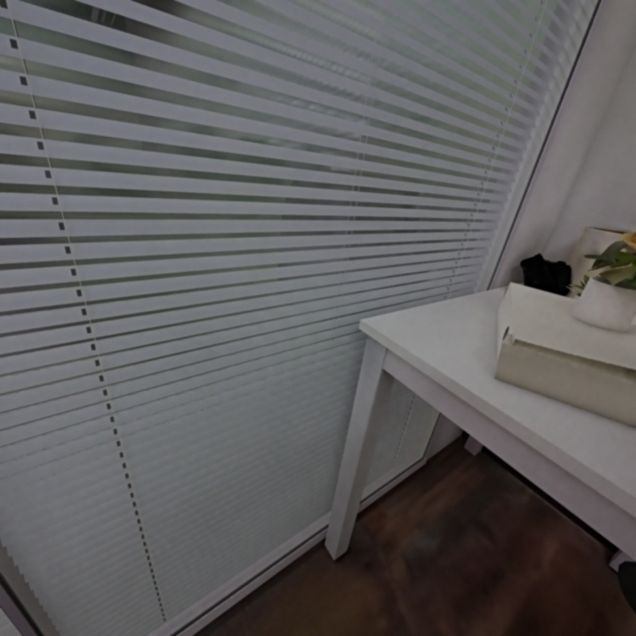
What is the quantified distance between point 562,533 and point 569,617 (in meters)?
0.258

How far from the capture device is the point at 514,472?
1.198 metres

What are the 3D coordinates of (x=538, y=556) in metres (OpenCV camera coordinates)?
(0.692, 0.751, 0.945)

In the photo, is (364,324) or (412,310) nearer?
(364,324)

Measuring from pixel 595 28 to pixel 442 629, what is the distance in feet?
4.666

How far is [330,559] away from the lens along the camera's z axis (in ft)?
2.884

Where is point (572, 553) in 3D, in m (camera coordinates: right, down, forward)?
(0.817, 0.755, 0.966)

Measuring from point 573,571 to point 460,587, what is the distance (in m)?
0.384

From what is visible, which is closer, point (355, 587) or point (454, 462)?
point (355, 587)

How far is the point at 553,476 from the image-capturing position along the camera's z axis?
35.3 centimetres

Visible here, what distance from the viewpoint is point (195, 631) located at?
0.714 metres

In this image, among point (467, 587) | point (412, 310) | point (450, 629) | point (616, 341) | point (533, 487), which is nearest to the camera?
point (616, 341)

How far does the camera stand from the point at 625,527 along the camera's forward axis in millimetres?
306

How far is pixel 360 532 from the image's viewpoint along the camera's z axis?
0.954 metres

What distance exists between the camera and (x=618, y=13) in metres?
0.651

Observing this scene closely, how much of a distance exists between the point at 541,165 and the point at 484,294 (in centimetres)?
33.1

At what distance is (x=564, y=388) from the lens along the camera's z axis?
406mm
